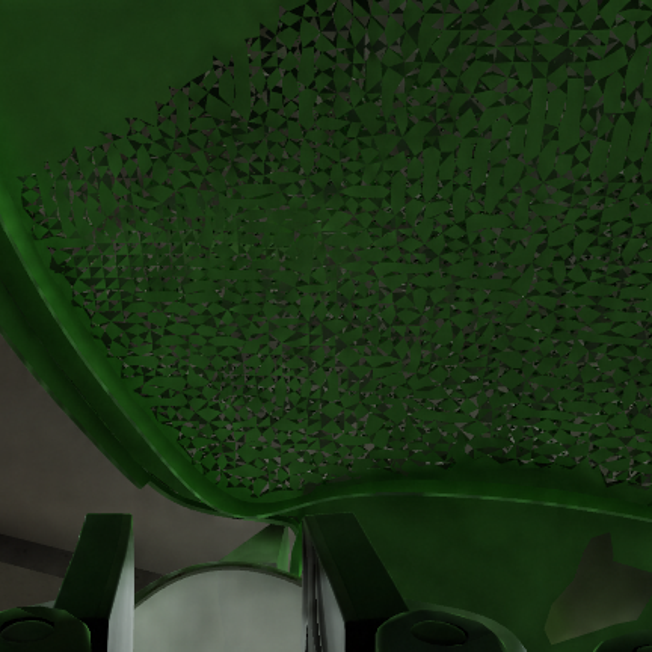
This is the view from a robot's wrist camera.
Question: quick check: the bin near (453,522) left or right of the tool tip
Reply in plain English.
Answer: With respect to the fingers, the bin near (453,522) is located on the right.

Question: Work out how much the end effector should move sideways and vertically to point at the spot at (150,35). Reply in plain English.
Answer: To center the spot at (150,35) on the tool axis, the gripper moves 1.1 cm left and 8.6 cm up.

